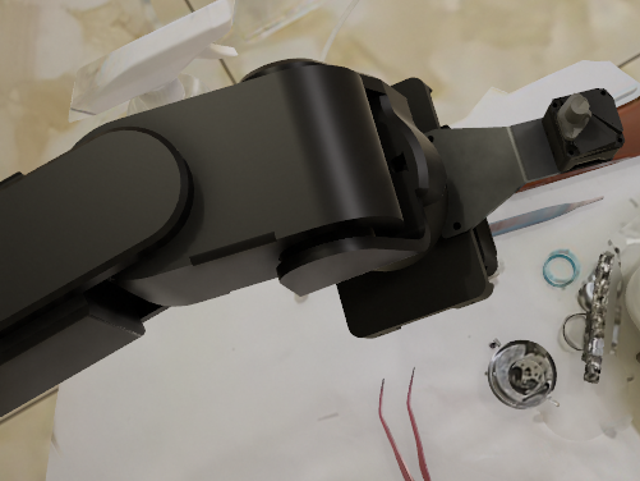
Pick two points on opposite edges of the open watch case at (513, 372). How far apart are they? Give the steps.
True size: about 3.7 cm
Opposite edges: (485, 375), (556, 370)
Apparent size = sqrt((556 - 485)^2 + (375 - 370)^2) = 71 px
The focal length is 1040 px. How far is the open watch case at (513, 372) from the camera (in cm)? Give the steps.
Distance from the camera = focal length * true size / apparent size = 1040 * 3.7 / 71 = 54.2 cm
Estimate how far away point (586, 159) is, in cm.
42.5
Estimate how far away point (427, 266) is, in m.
0.445
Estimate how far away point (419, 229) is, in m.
0.394
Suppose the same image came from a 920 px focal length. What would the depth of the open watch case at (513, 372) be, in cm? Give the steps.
Distance from the camera = focal length * true size / apparent size = 920 * 3.7 / 71 = 47.9 cm
